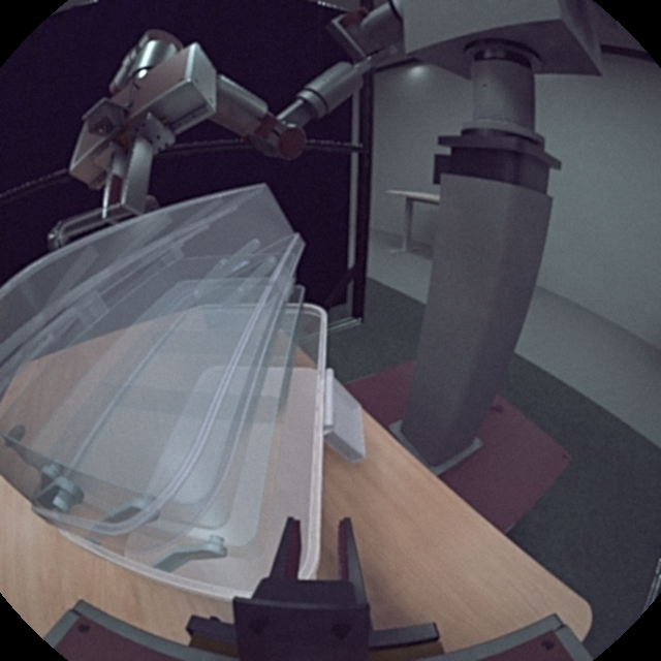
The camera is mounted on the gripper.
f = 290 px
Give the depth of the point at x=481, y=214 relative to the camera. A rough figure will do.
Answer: around 33 cm
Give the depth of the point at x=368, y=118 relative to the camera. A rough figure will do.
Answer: around 118 cm
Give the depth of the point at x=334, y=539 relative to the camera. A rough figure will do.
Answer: around 21 cm
